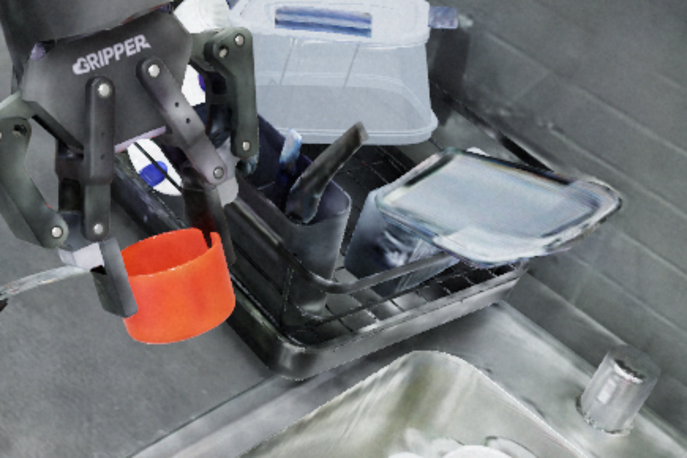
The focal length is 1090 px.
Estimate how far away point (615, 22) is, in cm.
92.8
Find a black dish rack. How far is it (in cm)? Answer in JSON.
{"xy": [319, 285], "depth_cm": 75.6}
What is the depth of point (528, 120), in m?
1.010
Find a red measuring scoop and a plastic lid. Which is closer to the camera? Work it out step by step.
Red measuring scoop: pixel (160, 278), depth ≈ 46.4 cm
Plastic lid: pixel (561, 212), depth ≈ 88.8 cm
Comparison: 46.4 < 88.8
Answer: red measuring scoop
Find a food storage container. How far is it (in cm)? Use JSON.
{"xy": [354, 19], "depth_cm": 86.8}
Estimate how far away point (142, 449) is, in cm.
75.8
